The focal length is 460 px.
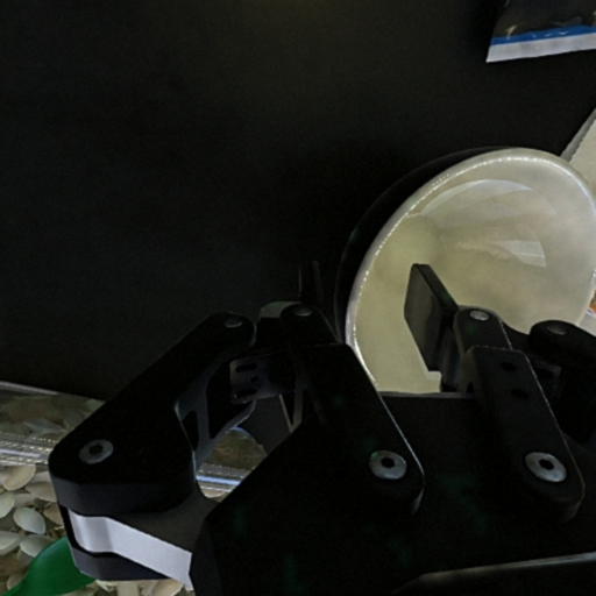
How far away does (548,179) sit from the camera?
178 mm

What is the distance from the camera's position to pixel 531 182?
0.185 m

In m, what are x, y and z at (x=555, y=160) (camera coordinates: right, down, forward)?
(0.089, -0.047, 0.159)

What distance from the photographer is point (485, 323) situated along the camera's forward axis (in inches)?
4.78

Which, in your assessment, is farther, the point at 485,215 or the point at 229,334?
the point at 485,215

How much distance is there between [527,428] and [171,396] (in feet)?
0.216

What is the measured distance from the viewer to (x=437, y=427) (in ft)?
0.292

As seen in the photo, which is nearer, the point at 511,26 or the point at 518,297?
the point at 511,26

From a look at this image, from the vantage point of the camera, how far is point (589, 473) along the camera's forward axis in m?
0.081

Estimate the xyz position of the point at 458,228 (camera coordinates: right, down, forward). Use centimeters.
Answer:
(7.7, -3.3, 22.2)

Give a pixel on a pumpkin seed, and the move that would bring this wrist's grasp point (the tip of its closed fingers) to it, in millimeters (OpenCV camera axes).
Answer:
(15, 476), offset (-135, 75, 12)

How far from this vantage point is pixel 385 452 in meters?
0.074

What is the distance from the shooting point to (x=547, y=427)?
0.265 ft

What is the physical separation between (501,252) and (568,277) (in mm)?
31

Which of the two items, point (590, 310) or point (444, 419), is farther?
point (590, 310)

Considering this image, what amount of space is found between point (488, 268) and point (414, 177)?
9.0cm

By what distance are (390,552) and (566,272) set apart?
0.585ft

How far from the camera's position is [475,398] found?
9.8 cm
